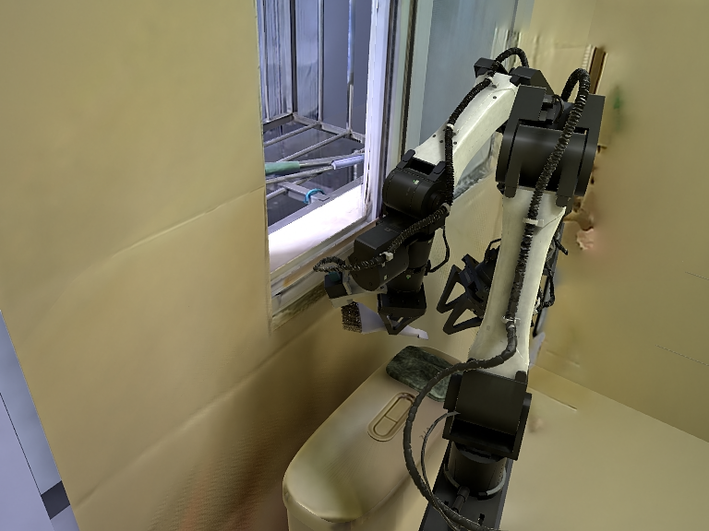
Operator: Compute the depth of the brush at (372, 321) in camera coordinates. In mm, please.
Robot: Its depth is about 913 millimetres.
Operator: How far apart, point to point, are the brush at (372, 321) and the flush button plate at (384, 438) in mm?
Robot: About 182 millimetres, straight-line.
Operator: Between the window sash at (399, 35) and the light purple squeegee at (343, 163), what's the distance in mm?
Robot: Roughly 496 millimetres.
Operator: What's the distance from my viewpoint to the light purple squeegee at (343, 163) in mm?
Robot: Around 1472 millimetres.
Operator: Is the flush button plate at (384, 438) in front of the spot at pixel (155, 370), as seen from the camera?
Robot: No
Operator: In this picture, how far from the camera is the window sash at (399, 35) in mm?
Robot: That's 1007 millimetres.
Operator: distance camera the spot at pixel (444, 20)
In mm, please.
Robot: It's 1079 millimetres away.
